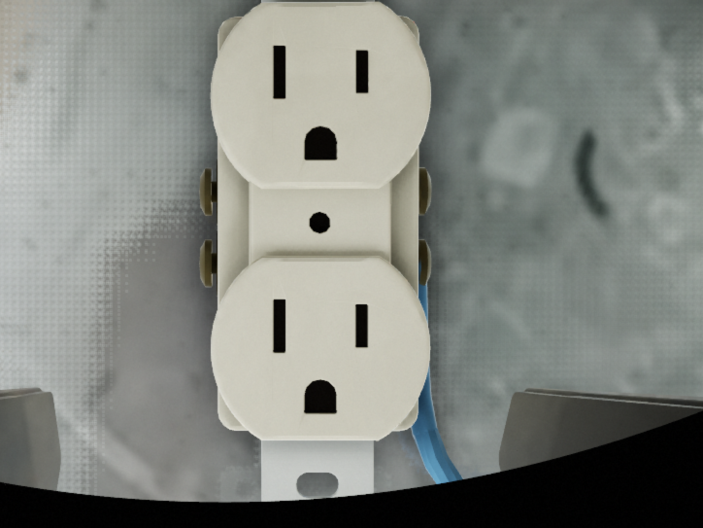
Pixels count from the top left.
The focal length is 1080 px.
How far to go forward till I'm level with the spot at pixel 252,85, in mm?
59 mm from the fingertips.

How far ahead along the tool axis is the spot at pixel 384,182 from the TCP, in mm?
50 mm forward.

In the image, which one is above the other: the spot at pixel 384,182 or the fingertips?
In the image, the spot at pixel 384,182 is above the fingertips.

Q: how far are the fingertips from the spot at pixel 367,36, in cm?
It's 6.8 cm.

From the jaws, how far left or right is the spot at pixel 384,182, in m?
From here, 0.018 m right.

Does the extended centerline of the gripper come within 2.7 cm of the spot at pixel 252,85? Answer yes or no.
yes

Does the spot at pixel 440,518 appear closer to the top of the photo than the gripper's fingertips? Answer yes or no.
No.

